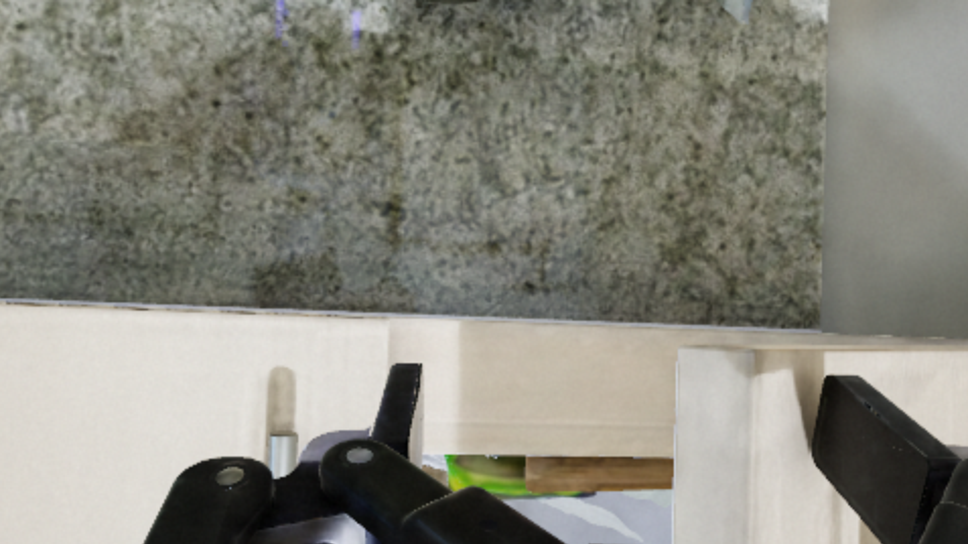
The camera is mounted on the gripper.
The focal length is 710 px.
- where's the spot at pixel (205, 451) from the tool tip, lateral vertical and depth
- 15.3 centimetres to the left; 9.5 centimetres down; 12.5 centimetres forward
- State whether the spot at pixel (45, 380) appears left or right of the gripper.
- Left
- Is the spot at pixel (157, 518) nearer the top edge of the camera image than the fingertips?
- No
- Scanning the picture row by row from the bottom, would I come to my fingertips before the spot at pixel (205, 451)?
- No
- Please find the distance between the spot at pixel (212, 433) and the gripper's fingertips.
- 21.6 centimetres
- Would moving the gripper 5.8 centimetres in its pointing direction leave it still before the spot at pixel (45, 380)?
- Yes
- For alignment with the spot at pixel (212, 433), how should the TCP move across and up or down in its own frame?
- 15.1 centimetres to the left; 8.7 centimetres down
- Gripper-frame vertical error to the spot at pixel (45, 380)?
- 6.1 centimetres down
